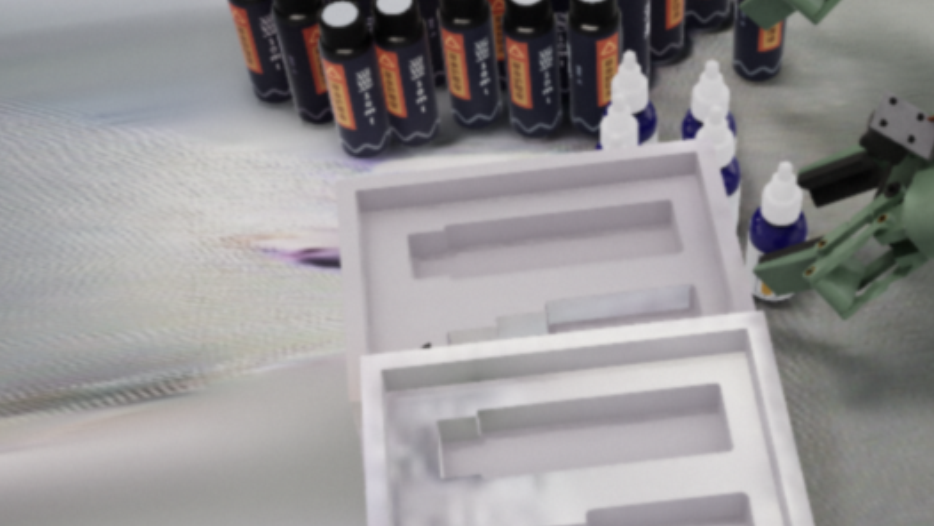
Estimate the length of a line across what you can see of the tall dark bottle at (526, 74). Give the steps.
Physical size ≈ 3.2 cm
Edges: (506, 76), (559, 71)
Size in the image = √((559 - 506)² + (76 - 71)²) = 53 px
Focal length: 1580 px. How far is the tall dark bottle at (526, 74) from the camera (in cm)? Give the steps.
Depth = focal length · physical size / size in the image = 1580 · 3.2 / 53 = 95.4 cm
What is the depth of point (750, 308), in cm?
73.0
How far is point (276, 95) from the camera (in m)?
1.03
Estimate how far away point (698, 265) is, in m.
0.77
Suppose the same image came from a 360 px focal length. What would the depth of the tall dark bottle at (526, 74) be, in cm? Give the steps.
Depth = focal length · physical size / size in the image = 360 · 3.2 / 53 = 21.7 cm
